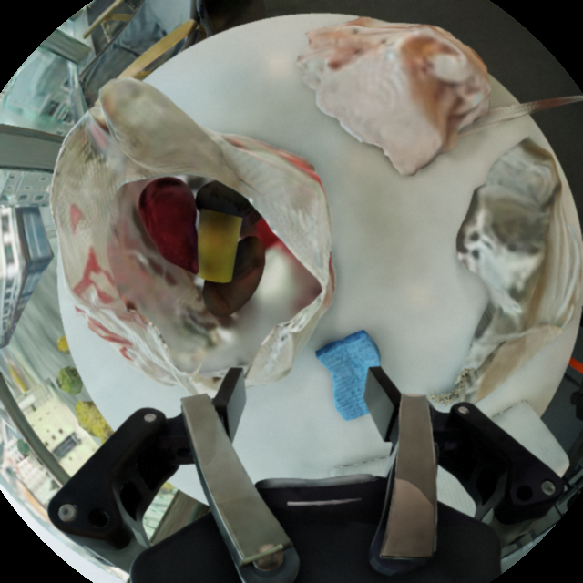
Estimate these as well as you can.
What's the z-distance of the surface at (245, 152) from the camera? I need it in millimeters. Roughly 195 millimeters.
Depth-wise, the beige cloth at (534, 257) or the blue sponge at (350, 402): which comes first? That would be the beige cloth.
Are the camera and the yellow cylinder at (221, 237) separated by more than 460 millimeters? No
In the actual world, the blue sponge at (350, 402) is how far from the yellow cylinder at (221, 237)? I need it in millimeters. The distance is about 235 millimeters.
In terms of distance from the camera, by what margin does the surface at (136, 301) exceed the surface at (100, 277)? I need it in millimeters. It's 108 millimeters deeper.
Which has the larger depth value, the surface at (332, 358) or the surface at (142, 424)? The farther one is the surface at (332, 358).
